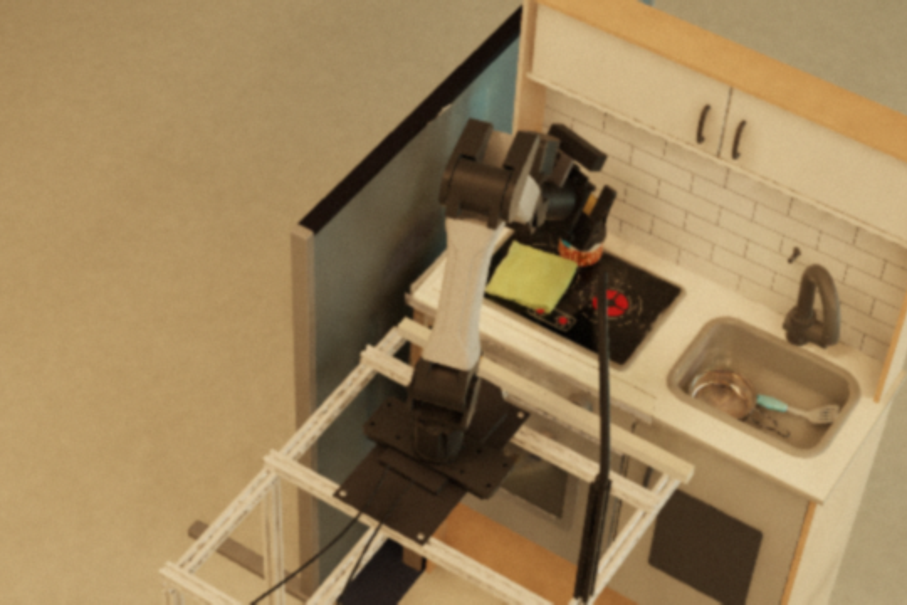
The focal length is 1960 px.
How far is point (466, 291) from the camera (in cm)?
241.5
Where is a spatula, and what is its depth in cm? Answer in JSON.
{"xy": [775, 404], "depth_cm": 280.5}
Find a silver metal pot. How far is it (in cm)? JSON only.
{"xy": [734, 390], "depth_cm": 283.1}
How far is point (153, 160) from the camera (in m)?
3.986
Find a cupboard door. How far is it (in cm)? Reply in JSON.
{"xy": [618, 78], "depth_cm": 264.5}
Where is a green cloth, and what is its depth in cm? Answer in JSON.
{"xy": [540, 284], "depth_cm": 284.3}
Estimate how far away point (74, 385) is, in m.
3.571
